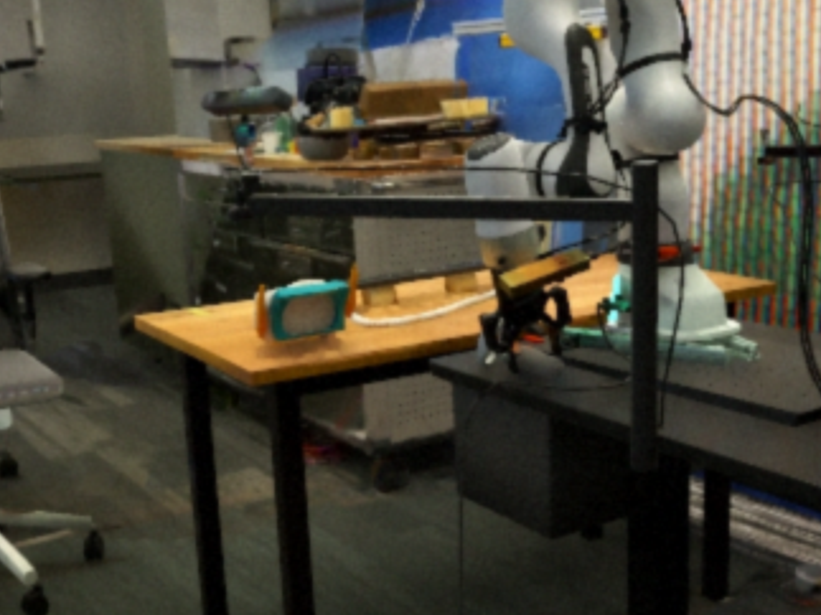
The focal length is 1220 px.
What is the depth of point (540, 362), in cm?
185.2
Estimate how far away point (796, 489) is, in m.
1.415
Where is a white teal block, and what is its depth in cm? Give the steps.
Location: (308, 318)
Endpoints: (254, 319), (355, 297)
Size in pixels = sqrt((355 - 254)**2 + (319 - 297)**2) = 103 px
True size ~ 18.9 cm
Depth = focal length * true size / size in pixels = 1220 * 18.9 / 103 = 223.9 cm
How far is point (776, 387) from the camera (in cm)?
172.3
